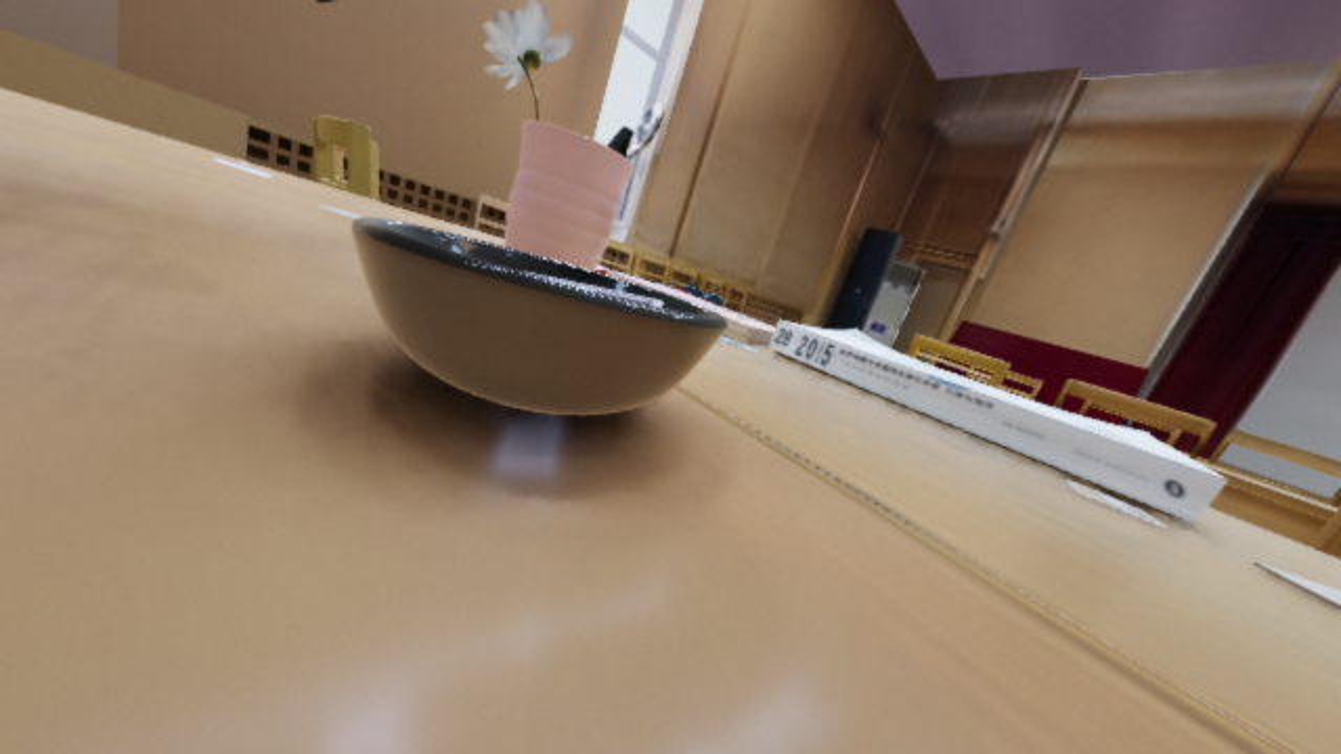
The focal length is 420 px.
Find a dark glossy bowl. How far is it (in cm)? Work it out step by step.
Pixel: (573, 365)
Endpoints: (367, 286), (684, 376)
Span in pixels = sqrt((684 - 367)**2 + (376 - 286)**2) = 330 px
Actual span ~ 6.5 cm
Distance = focal length * actual span / span in pixels = 420 * 6.5 / 330 = 8.3 cm
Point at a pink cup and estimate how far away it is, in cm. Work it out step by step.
Pixel: (550, 183)
Endpoints: (513, 181), (615, 209)
Span in pixels = sqrt((615 - 513)**2 + (209 - 181)**2) = 106 px
Actual span ~ 7.0 cm
Distance = focal length * actual span / span in pixels = 420 * 7.0 / 106 = 27.7 cm
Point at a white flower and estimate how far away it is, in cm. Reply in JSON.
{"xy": [520, 55], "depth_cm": 28.7}
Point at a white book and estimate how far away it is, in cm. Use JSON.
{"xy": [946, 392], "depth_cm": 30.3}
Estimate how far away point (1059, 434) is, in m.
0.26
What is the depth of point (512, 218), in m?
0.28
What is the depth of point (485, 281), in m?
0.07
